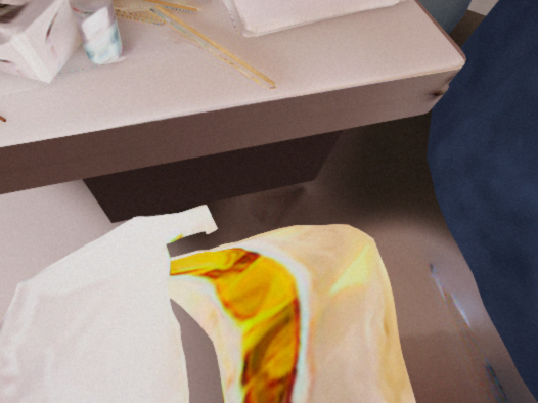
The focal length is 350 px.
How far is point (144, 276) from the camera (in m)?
0.325
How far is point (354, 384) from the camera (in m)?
0.312
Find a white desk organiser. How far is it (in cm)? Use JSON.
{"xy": [36, 34], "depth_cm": 36.7}
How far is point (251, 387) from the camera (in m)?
0.312
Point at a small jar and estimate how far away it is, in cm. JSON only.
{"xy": [86, 14], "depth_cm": 37.1}
